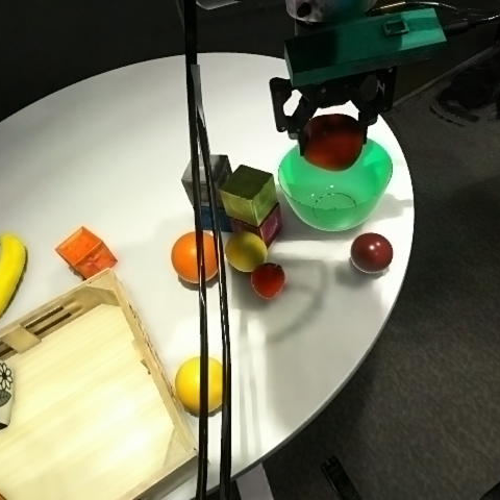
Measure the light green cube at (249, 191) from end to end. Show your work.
True size ≈ 7.3 cm
Edges: (239, 219), (258, 169)
Size in pixels = sqrt((258 - 239)^2 + (219 - 169)^2) = 53 px
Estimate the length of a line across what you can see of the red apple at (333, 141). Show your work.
True size ≈ 7.2 cm
Edges: (333, 113), (333, 171)
Size in pixels = 171 - 113 = 58 px
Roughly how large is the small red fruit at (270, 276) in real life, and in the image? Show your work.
True size ≈ 4.7 cm
Edges: (255, 291), (281, 266)
Size in pixels = sqrt((281 - 255)^2 + (291 - 266)^2) = 36 px
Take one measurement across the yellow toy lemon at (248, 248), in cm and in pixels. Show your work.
True size ≈ 5.4 cm
Edges: (228, 261), (262, 240)
Size in pixels = sqrt((262 - 228)^2 + (261 - 240)^2) = 40 px
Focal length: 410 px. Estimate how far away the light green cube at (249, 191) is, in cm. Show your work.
Distance from the camera = focal length * true size / size in pixels = 410 * 7.3 / 53 = 56.5 cm
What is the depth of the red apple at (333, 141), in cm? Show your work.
Distance from the camera = focal length * true size / size in pixels = 410 * 7.2 / 58 = 50.9 cm
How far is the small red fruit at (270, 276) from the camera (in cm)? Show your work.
Distance from the camera = focal length * true size / size in pixels = 410 * 4.7 / 36 = 53.5 cm
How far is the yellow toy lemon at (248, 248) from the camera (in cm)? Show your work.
Distance from the camera = focal length * true size / size in pixels = 410 * 5.4 / 40 = 55.4 cm
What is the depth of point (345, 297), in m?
0.523
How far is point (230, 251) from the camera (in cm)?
54.8
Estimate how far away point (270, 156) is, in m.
0.720
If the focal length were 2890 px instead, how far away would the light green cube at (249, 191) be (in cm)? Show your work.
Distance from the camera = focal length * true size / size in pixels = 2890 * 7.3 / 53 = 398.1 cm
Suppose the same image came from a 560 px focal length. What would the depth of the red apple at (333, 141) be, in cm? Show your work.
Distance from the camera = focal length * true size / size in pixels = 560 * 7.2 / 58 = 69.5 cm
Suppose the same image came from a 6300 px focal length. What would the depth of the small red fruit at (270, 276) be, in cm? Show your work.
Distance from the camera = focal length * true size / size in pixels = 6300 * 4.7 / 36 = 822.5 cm
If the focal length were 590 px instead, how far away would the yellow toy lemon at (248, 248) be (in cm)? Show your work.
Distance from the camera = focal length * true size / size in pixels = 590 * 5.4 / 40 = 79.7 cm
